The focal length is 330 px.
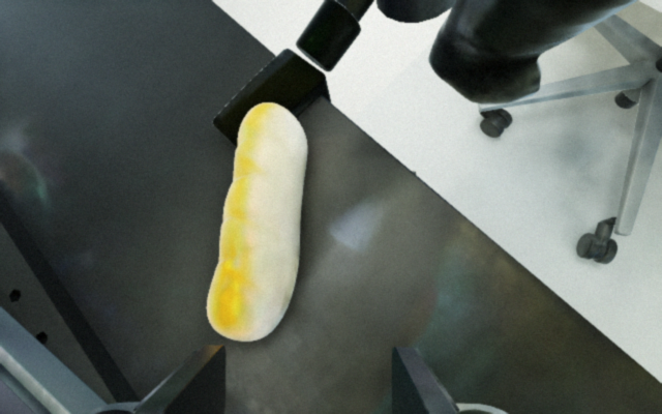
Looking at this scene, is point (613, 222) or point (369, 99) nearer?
point (613, 222)

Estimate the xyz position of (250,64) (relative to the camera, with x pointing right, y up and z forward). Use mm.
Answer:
(-42, 74, 170)

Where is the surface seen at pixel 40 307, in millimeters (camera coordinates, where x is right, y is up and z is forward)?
(-128, -44, 144)

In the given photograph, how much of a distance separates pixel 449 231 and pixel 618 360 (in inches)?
2.90

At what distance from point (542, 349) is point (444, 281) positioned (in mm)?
42

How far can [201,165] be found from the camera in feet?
0.53

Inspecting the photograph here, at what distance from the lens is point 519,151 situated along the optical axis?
0.87 meters

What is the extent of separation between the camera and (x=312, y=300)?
0.14m

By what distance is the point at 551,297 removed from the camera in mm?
127

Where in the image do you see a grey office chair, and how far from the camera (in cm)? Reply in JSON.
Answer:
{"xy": [648, 89], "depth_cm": 69.8}

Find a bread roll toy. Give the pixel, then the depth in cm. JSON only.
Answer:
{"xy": [254, 301], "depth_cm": 12.1}

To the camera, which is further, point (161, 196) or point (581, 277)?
point (581, 277)

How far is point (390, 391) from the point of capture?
0.13 meters

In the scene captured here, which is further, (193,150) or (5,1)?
(5,1)

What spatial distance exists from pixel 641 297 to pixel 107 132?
1.04m

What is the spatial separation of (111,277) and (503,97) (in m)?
0.18

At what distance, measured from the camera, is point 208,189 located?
6.19 inches

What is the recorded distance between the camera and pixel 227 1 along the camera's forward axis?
113.9 centimetres

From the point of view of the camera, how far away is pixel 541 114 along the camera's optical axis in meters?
0.88
